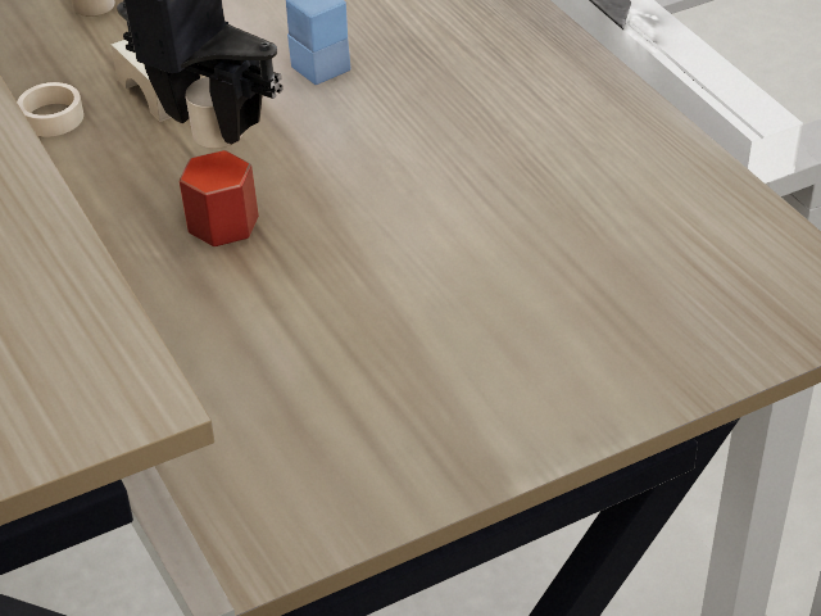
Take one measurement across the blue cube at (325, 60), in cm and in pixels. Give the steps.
Actual size ≈ 4.0 cm
Endpoints: (290, 58), (350, 63)
Size in pixels = √((350 − 290)² + (63 − 58)²) = 60 px
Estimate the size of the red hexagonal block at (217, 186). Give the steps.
Actual size ≈ 5.3 cm
Endpoints: (212, 152), (227, 243)
Size in pixels = √((227 − 212)² + (243 − 152)²) = 92 px
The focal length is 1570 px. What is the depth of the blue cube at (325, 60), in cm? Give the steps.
Distance = focal length × actual size / size in pixels = 1570 × 4.0 / 60 = 104.7 cm
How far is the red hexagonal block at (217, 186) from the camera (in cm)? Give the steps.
Distance = focal length × actual size / size in pixels = 1570 × 5.3 / 92 = 90.4 cm
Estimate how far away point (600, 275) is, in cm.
88.4
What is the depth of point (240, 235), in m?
0.91
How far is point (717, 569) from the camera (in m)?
1.37
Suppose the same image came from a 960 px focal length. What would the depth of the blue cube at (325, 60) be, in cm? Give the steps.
Distance = focal length × actual size / size in pixels = 960 × 4.0 / 60 = 64.0 cm
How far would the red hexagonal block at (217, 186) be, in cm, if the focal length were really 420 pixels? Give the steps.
Distance = focal length × actual size / size in pixels = 420 × 5.3 / 92 = 24.2 cm
